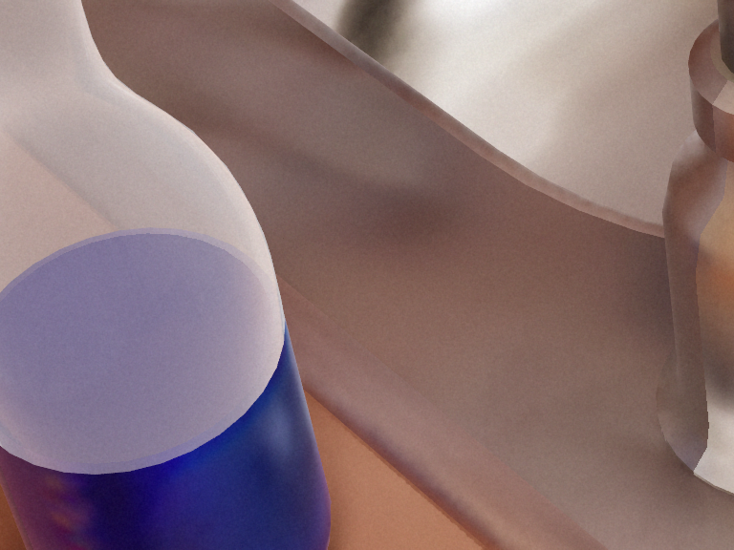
depth at point 190,537	485 millimeters
depth at point 364,491	537 millimeters
depth at point 335,390	552 millimeters
depth at point 495,492	527 millimeters
